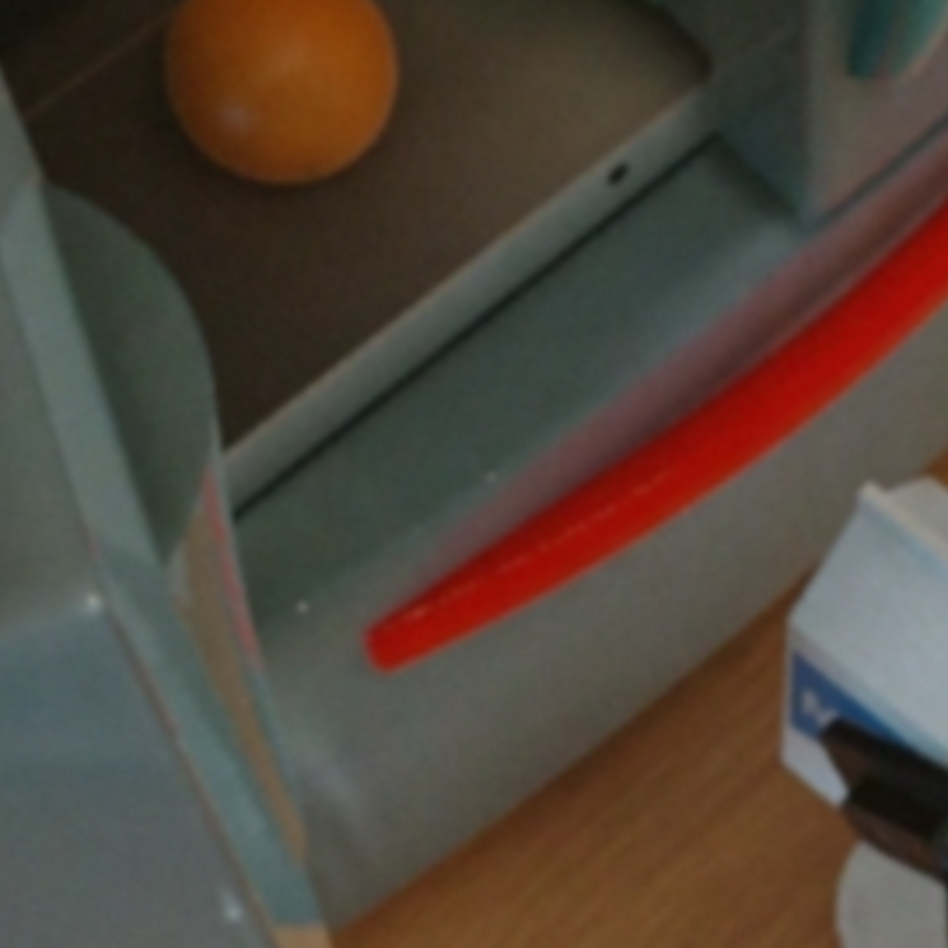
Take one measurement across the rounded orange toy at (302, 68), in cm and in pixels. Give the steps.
True size ≈ 4.9 cm
Edge pixels: (165, 68), (395, 68)
Size in the image = 395 − 165 = 230 px
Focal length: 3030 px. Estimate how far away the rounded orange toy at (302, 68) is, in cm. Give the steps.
Distance from the camera = focal length × true size / size in the image = 3030 × 4.9 / 230 = 64.6 cm
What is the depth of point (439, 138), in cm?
69.2
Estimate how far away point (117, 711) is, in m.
0.309
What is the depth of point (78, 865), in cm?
34.0
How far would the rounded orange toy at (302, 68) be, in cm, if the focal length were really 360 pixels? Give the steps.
Distance from the camera = focal length × true size / size in the image = 360 × 4.9 / 230 = 7.7 cm
